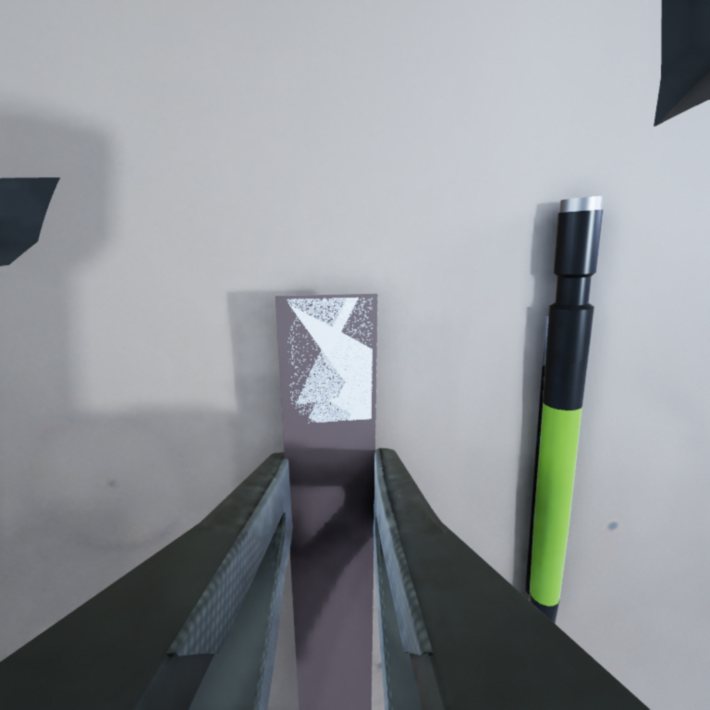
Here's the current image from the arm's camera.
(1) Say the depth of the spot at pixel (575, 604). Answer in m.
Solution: 0.144
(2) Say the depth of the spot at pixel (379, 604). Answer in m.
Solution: 0.081
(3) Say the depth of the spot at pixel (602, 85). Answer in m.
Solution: 0.097
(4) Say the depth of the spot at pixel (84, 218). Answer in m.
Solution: 0.096
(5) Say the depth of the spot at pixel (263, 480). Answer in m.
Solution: 0.081
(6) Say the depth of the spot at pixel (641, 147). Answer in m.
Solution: 0.101
